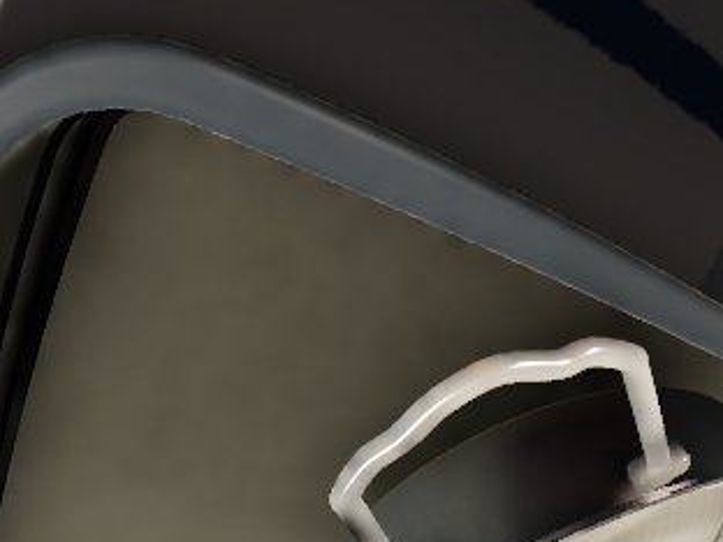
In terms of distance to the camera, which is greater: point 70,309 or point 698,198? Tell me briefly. Point 70,309, by depth.
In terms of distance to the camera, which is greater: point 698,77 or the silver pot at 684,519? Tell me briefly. The silver pot at 684,519, by depth.
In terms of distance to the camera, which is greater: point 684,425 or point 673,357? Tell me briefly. Point 673,357, by depth.
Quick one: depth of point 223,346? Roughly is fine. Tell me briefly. The depth is 11 cm.
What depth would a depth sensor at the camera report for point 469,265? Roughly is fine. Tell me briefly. Close to 11 cm.
